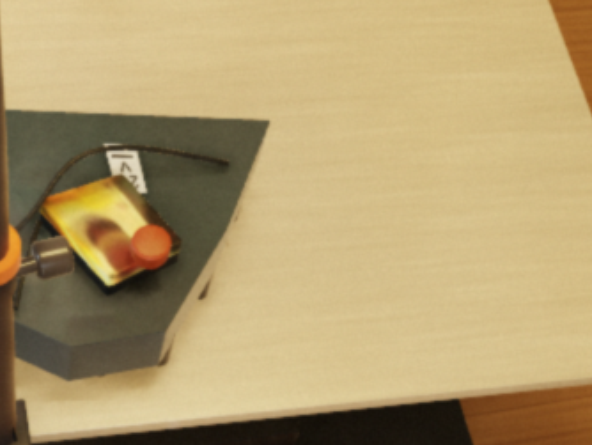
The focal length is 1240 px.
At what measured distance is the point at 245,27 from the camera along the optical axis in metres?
1.641

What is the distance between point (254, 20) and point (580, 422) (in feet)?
3.372

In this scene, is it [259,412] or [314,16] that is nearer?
[259,412]

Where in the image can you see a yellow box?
[123,234]

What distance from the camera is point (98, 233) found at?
4.046 ft

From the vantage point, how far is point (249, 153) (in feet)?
4.471

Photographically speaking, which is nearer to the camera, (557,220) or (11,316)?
(11,316)

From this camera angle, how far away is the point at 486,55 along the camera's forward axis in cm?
169.2

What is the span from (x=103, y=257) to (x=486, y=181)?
0.573 metres

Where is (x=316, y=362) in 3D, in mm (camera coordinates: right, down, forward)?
(23, 159, 1423)

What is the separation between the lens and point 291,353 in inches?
55.99

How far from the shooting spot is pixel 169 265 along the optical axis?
127.7 centimetres

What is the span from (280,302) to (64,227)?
319 mm

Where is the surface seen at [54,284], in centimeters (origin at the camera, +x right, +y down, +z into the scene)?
(-24.4, 6.3, 124.8)

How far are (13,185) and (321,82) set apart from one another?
19.17 inches

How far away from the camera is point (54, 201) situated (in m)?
1.240

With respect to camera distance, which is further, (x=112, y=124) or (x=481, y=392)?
(x=481, y=392)

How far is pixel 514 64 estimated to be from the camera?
5.556ft
